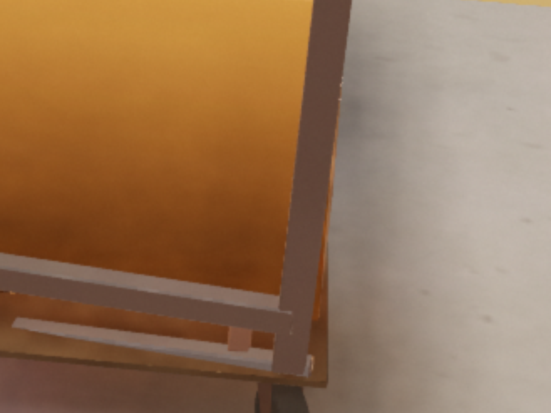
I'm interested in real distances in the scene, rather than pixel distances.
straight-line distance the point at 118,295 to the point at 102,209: 0.12 m
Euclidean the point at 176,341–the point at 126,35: 0.39 m
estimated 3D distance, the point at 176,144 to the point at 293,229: 0.20 m
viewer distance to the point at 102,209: 1.94 m
